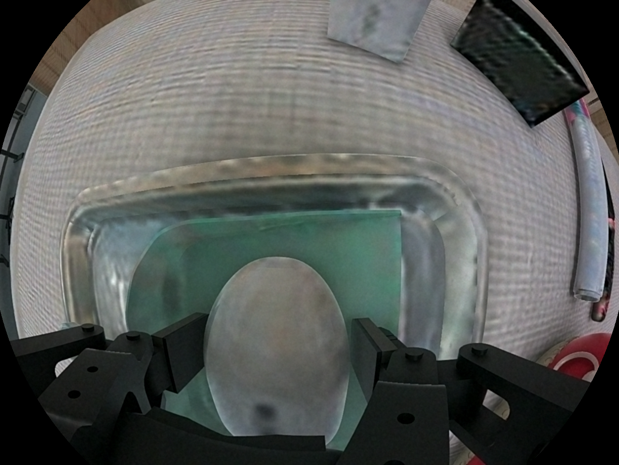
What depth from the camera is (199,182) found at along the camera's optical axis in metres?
0.083

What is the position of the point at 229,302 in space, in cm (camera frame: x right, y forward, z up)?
(-2.8, 7.0, -2.4)

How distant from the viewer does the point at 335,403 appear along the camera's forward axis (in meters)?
0.062

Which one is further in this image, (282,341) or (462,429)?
(282,341)

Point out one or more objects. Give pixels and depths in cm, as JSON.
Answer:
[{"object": "black box", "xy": [472, 47], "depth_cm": 10.0}, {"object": "white computer mouse", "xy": [258, 313], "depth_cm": 6.7}]

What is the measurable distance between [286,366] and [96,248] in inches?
5.70

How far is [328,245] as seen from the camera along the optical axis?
98mm

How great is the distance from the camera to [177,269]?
0.094 metres

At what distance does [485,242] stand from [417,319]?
0.051 meters

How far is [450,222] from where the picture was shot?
91 mm

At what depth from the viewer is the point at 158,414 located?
0.022m

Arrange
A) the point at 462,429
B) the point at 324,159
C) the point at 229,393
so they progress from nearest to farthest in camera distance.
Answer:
the point at 462,429
the point at 229,393
the point at 324,159

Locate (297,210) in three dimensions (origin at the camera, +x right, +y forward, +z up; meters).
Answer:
(-0.006, 0.101, 0.010)

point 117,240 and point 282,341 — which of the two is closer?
point 282,341

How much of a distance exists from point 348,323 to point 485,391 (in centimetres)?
6.8

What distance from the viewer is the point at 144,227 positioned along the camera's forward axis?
0.328ft

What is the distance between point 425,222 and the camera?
3.98 inches

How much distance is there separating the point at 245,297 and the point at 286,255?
3.1cm
